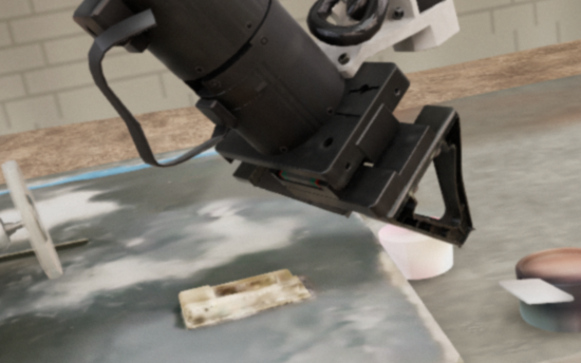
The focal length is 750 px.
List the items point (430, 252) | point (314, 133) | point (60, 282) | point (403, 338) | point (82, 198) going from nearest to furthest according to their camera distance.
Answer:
point (314, 133)
point (403, 338)
point (430, 252)
point (60, 282)
point (82, 198)

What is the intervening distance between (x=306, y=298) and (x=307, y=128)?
168 millimetres

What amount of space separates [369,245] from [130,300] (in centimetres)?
17.6

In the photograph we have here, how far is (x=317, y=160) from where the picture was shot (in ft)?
1.101

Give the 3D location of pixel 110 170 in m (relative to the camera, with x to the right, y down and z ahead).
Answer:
(-0.227, -0.014, 0.954)

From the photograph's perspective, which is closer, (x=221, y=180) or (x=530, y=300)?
(x=530, y=300)

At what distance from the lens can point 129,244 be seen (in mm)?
654

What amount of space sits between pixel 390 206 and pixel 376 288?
0.523ft

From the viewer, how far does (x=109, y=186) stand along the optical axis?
0.873 meters

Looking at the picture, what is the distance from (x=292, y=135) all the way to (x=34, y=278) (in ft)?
1.152

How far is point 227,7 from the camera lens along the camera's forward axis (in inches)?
12.25

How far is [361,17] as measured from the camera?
36.2cm

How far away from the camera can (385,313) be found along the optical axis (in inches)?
17.41

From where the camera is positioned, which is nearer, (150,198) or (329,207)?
(329,207)

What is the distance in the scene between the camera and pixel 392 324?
16.85 inches

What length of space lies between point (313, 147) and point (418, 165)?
4.9 cm

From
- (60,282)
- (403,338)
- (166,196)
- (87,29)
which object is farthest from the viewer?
(166,196)

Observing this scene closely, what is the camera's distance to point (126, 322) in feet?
1.630

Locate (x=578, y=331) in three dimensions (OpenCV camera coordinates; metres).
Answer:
(0.167, 0.087, 0.431)

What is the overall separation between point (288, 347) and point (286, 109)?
15.2 centimetres

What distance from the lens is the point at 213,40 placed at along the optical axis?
1.030 feet

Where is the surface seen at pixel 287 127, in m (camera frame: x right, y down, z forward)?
(-0.001, -0.025, 0.345)

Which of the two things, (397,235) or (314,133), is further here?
(397,235)
